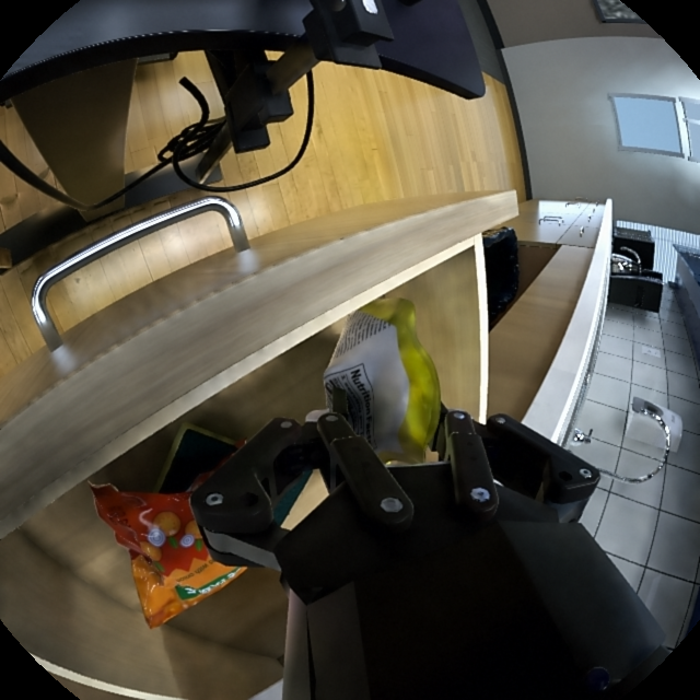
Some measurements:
Operator: What's the depth to the faucet spout seen at (664, 427) (cm)? No need to be exact. Write numbers in words.
Robot: Fifty centimetres.
Operator: Give me the range from the camera to the dark green sponge seen at (199, 453). Measure in cm. No need to be exact. Write numbers in words.
Robot: Sixteen centimetres.
Operator: Please verify whether the lens is less than 20 centimetres from the spot at (324, 311).
Robot: Yes.
Operator: How far back from the lens is the spot at (318, 96) (cm)? No need to be exact. Write numbers in words.
Robot: Eighty-four centimetres.
Operator: Give me the depth of the spot at (280, 636). Measure in cm. No need to be exact. Write numbers in words.
Robot: Twenty-eight centimetres.
Operator: How much farther than the spot at (378, 339) is the spot at (611, 456) from the camera (cm)? No need to be exact. Write numbers in words.
Robot: Fifty-seven centimetres.
Operator: Determine the distance from the faucet spout seen at (664, 427) to the spot at (313, 31). Measure in cm. No need to be exact. Write numbers in words.
Robot: One hundred four centimetres.
